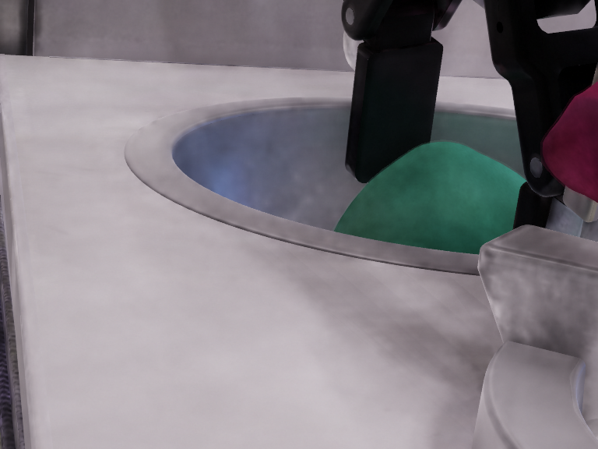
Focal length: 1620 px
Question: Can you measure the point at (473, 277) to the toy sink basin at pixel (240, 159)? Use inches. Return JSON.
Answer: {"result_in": 5.4}

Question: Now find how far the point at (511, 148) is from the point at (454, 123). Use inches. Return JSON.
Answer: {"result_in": 0.7}

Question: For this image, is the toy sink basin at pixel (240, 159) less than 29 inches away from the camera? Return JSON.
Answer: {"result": true}

